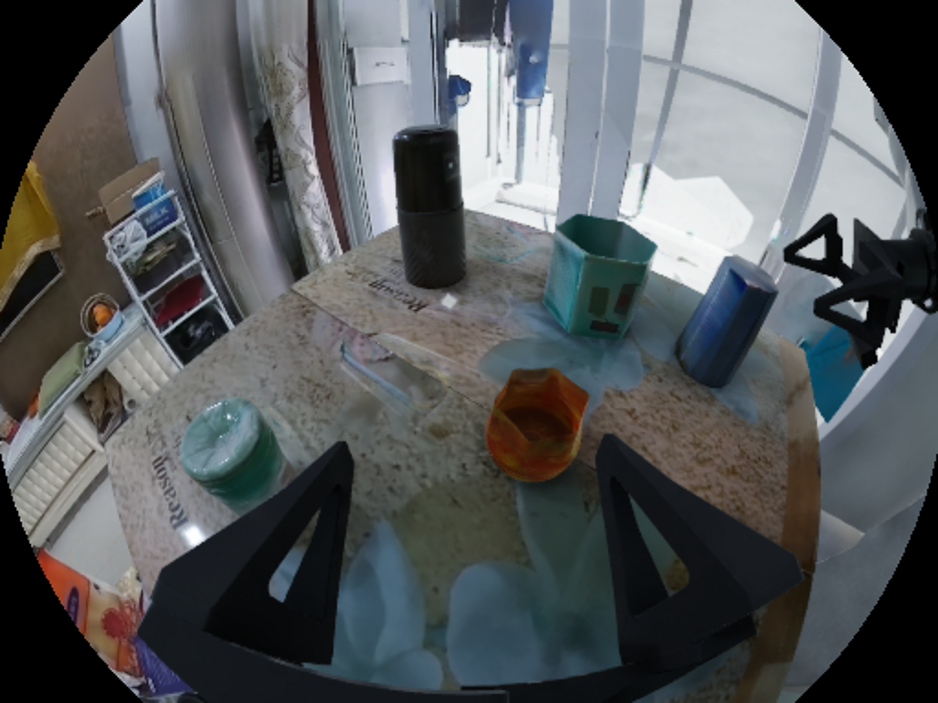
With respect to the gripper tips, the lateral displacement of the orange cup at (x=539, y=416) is 5.4 centimetres to the right.
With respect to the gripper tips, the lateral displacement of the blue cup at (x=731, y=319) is 22.8 centimetres to the right.
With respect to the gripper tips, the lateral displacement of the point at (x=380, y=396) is 7.8 centimetres to the left.
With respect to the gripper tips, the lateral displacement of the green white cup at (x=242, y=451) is 12.6 centimetres to the left.
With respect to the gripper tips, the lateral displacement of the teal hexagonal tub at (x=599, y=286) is 11.6 centimetres to the right.
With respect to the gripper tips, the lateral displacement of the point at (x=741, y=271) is 23.2 centimetres to the right.
